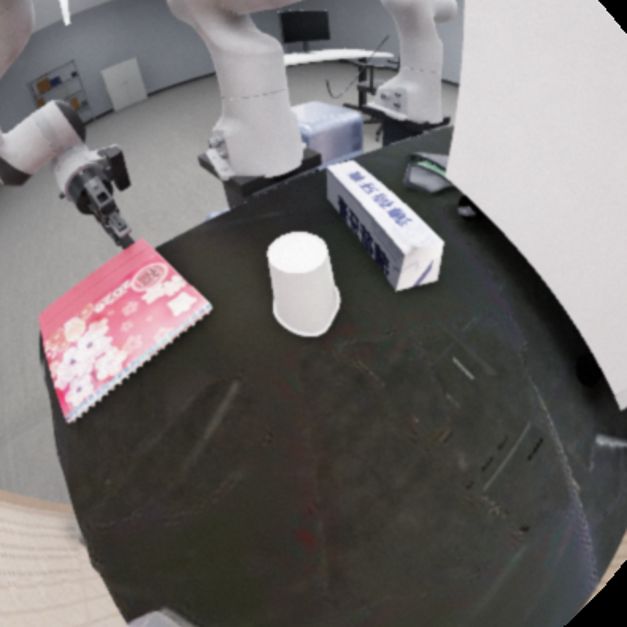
Along the viewing direction, how far away is the white paper cup @ <310, 308>? Give it in m. -> 0.277 m
Along the viewing direction, how far away is the red desk calendar @ <100, 313>? Give it in m. -> 0.310 m
Along the viewing direction, how far away is the spot at <472, 180>? Give it in m. -> 0.343 m
Along the viewing direction, how far away is the spot at <365, 548>? Give it in m. -> 0.182 m
Along the viewing direction, how far away is the spot at <489, 421>? Give it in m. -> 0.236 m
Along the viewing direction, how far away is the spot at <508, 310>? Give it in m. -> 0.308 m
The spot at <313, 481> is how far from the camera? Give it in m. -> 0.217 m
Compute the depth of the spot at <491, 380> in camera coordinates. Give it in m. -> 0.260 m
